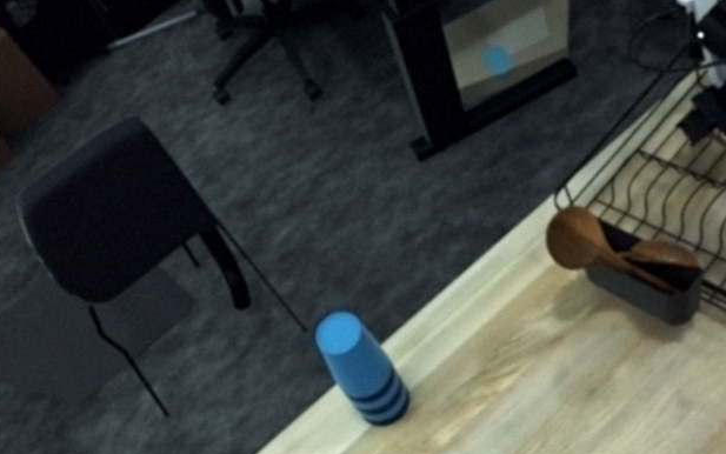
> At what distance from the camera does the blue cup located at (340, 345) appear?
2.8 ft.
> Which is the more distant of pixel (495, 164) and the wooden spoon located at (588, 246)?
Pixel (495, 164).
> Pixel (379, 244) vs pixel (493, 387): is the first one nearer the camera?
No.
